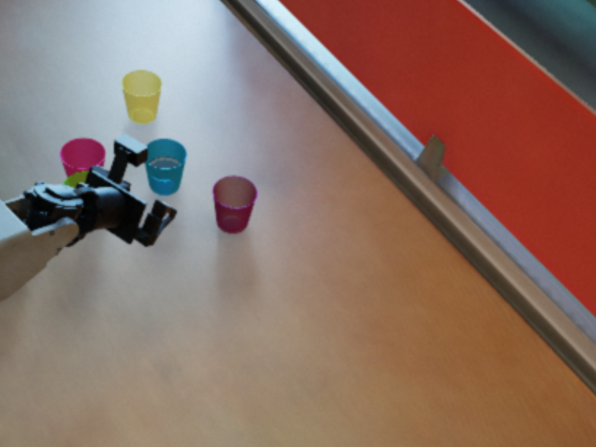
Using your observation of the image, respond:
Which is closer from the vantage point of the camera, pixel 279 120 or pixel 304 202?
pixel 304 202

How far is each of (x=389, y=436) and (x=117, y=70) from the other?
945mm

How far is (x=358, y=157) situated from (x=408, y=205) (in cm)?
14.9

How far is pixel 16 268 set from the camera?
105.1cm

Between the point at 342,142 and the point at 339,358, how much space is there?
1.668 ft

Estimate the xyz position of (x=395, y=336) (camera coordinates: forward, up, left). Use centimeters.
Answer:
(141.1, -18.8, -16.1)

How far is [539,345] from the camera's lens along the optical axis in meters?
1.44

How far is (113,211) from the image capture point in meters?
1.18

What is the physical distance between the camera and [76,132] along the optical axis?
163.5cm

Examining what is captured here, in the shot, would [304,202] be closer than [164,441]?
No

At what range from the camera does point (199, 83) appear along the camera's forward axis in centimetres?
177.1

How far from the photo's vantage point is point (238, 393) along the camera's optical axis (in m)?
1.31

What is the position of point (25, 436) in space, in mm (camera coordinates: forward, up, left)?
(1219, -303, 389)

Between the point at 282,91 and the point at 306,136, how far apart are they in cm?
14.0

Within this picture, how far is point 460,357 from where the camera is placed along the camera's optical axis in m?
1.40

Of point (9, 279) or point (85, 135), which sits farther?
point (85, 135)

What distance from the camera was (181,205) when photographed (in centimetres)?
154.5
